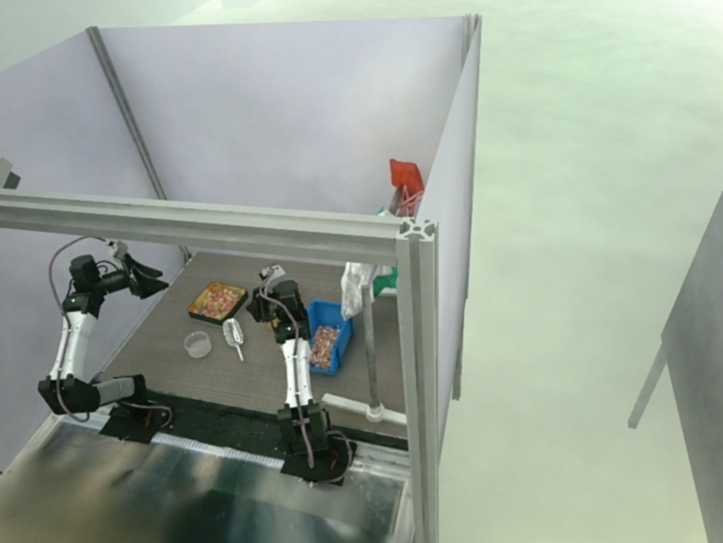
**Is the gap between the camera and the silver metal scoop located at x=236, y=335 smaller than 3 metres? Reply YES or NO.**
YES

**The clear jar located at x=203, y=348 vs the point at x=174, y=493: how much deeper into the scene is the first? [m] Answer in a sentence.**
Seen from the camera, the clear jar located at x=203, y=348 lies further off than the point at x=174, y=493 by about 0.35 metres.

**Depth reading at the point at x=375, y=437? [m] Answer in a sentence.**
In camera coordinates, the point at x=375, y=437 has a depth of 1.47 metres.

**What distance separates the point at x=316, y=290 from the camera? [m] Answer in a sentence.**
The distance between the lens and the point at x=316, y=290 is 1.96 metres.

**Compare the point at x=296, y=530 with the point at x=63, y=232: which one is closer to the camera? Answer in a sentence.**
Between the point at x=296, y=530 and the point at x=63, y=232, the lens is nearest to the point at x=63, y=232.

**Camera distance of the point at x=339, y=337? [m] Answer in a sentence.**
Measured from the camera, the point at x=339, y=337 is 1.62 metres away.

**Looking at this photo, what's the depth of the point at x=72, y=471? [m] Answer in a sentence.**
Relative to the camera, the point at x=72, y=471 sits at a depth of 1.48 metres.

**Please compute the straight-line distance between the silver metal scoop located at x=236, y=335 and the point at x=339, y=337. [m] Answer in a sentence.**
The 3D distance between the silver metal scoop located at x=236, y=335 and the point at x=339, y=337 comes to 0.42 metres.

